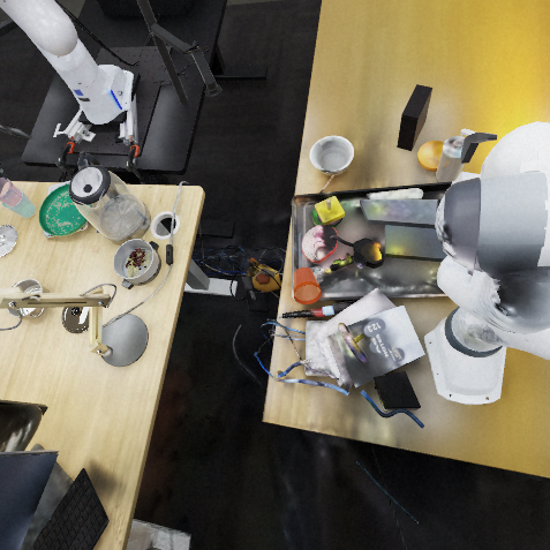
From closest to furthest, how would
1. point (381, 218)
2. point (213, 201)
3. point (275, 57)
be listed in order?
point (381, 218) → point (213, 201) → point (275, 57)

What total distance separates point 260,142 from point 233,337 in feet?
3.469

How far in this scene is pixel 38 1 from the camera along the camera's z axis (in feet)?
3.386

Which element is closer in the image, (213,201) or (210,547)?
(210,547)

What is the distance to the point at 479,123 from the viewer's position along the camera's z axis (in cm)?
134.9

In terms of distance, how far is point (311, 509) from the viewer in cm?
168.0

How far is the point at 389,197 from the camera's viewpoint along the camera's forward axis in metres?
1.279

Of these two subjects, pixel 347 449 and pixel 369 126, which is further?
pixel 347 449

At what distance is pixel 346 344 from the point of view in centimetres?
110.6

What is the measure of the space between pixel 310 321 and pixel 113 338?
54.7 centimetres

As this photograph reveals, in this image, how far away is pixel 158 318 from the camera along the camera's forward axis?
1.199 metres

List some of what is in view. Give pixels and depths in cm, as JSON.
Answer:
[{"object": "clear glass kettle", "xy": [127, 220], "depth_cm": 121.2}, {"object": "pink cup", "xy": [1, 185], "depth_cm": 132.0}, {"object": "black box", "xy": [419, 102], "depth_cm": 123.6}, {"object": "orange-red cup", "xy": [302, 289], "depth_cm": 123.2}]

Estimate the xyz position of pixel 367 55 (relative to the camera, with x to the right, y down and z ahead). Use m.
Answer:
(0.309, -0.745, 1.513)

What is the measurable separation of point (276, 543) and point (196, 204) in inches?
50.95

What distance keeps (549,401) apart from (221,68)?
84.90 inches

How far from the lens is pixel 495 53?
1.430 metres

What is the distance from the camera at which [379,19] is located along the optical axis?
156.2cm

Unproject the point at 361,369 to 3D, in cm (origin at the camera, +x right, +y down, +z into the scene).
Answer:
(20.7, 23.0, 108.6)
